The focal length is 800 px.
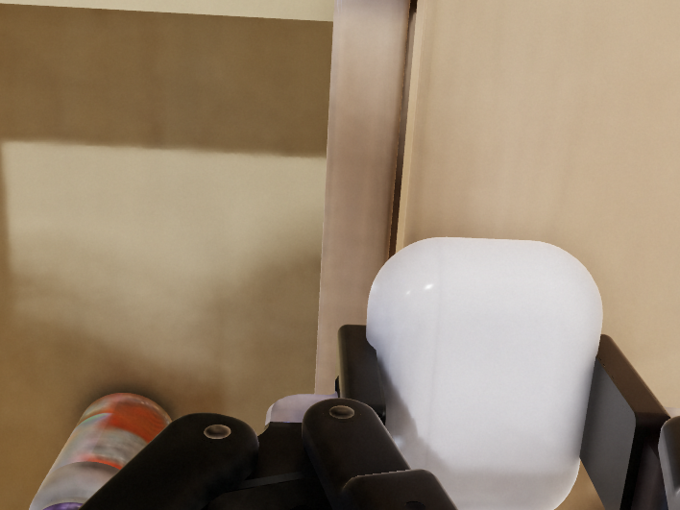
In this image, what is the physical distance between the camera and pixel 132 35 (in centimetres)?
35.5

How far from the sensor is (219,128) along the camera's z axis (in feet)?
1.208

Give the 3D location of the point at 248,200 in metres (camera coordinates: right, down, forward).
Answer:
(-0.043, -0.026, 0.379)

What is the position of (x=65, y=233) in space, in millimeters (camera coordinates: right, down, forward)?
(-132, -10, 384)

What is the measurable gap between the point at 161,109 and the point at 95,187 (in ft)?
0.162

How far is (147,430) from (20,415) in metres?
0.079

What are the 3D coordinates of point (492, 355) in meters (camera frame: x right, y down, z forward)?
(0.028, 0.019, 0.148)

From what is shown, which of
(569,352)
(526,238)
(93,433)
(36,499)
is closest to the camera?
(569,352)

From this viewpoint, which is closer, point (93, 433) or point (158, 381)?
point (93, 433)

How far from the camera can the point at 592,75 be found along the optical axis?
178 mm

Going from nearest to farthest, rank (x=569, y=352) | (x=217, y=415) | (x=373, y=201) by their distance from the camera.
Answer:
(x=217, y=415)
(x=569, y=352)
(x=373, y=201)

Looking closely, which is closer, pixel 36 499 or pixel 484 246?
pixel 484 246

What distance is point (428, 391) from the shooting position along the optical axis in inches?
5.91

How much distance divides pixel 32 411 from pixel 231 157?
0.172 metres

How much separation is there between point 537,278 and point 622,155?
0.055 metres

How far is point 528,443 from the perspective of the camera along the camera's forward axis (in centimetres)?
15.3

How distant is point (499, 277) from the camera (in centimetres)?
14.5

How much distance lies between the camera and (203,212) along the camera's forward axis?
1.249 feet

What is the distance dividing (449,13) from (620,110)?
44 mm

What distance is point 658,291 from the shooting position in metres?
0.194

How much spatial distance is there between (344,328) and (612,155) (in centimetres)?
7.5

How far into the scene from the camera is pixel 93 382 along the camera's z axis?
1.341 ft

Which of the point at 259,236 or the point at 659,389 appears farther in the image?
the point at 259,236
